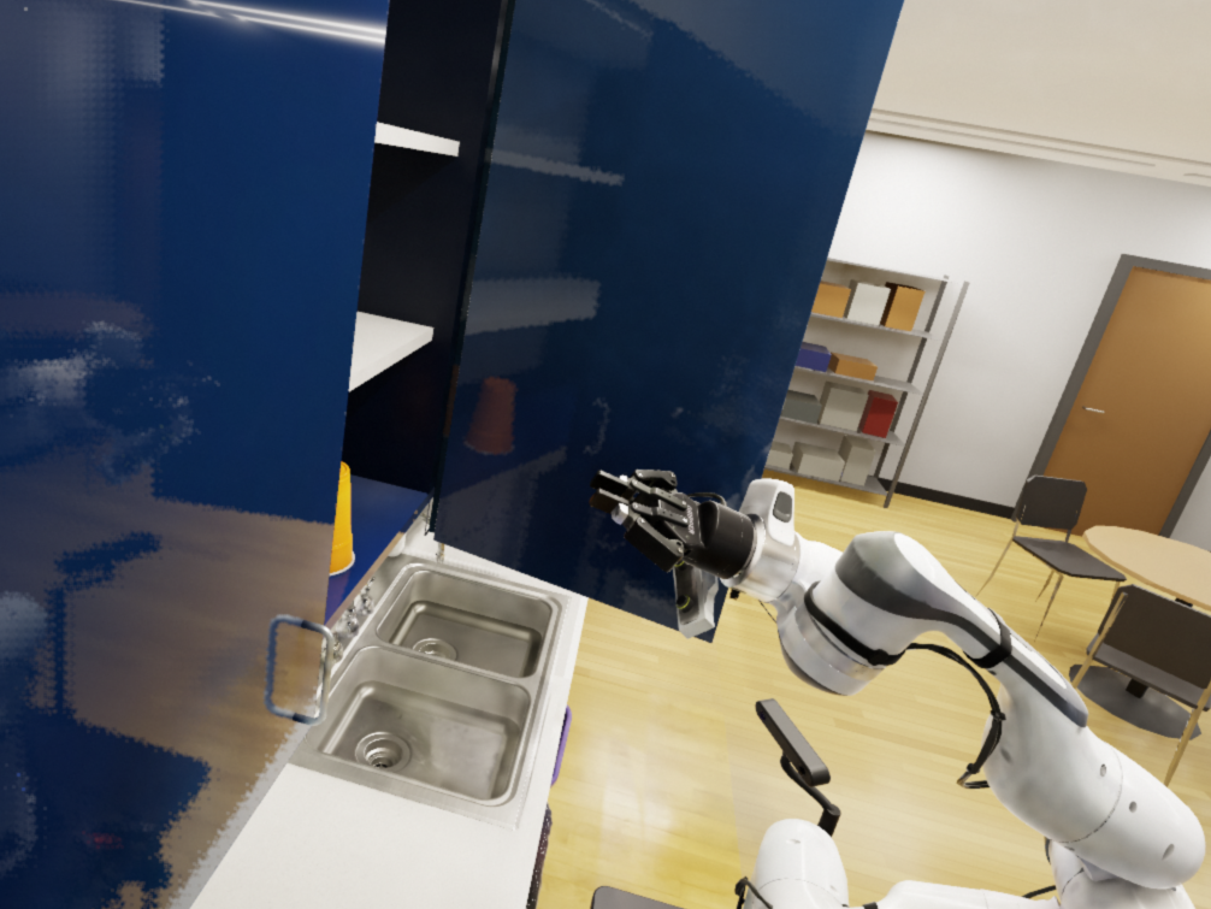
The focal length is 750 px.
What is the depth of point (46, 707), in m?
0.35
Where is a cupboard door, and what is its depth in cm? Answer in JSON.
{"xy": [654, 127], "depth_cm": 88.6}
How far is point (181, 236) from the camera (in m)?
0.37
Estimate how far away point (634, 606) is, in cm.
104.2
